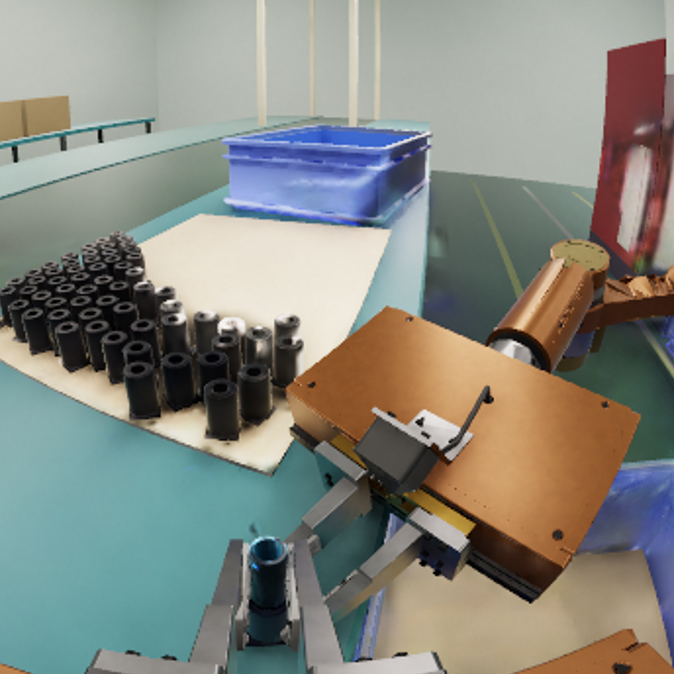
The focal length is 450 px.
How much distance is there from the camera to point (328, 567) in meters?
0.195

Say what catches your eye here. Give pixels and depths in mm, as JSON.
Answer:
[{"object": "blue tub", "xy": [347, 181], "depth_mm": 627}]

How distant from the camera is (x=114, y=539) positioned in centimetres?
19.0

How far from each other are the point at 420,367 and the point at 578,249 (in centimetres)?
17.2

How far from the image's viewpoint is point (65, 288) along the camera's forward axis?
34.6cm

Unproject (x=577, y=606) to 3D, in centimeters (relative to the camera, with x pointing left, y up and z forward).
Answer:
(-35.7, -40.8, 52.3)

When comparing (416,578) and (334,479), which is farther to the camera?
(416,578)

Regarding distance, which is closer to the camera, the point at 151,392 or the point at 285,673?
the point at 285,673

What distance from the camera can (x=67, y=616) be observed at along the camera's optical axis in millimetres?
148

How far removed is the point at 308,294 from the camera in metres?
0.438

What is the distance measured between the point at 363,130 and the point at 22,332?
2.788 feet

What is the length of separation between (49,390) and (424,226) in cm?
56.4

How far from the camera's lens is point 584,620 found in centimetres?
50.1

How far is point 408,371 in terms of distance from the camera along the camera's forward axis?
223mm

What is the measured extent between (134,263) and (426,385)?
0.327 metres

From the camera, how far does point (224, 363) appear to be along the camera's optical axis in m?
0.270

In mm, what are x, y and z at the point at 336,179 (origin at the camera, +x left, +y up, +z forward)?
(-1, 231, 632)

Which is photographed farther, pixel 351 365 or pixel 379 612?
pixel 379 612
